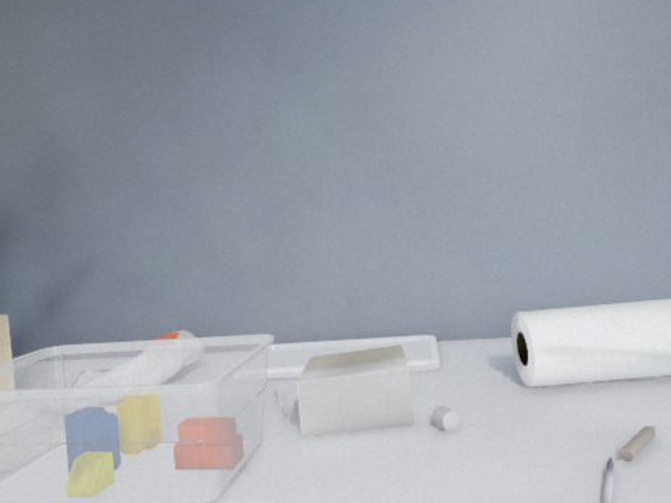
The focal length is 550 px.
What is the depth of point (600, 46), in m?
0.987
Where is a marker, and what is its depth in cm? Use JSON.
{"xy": [641, 442], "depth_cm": 51.1}
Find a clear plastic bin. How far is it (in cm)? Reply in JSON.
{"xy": [24, 448], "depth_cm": 50.4}
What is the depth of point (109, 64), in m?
1.162
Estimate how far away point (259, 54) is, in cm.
110.3
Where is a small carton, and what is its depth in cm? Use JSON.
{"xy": [378, 378], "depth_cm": 63.1}
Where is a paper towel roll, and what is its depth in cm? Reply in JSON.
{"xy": [598, 335], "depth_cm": 69.1}
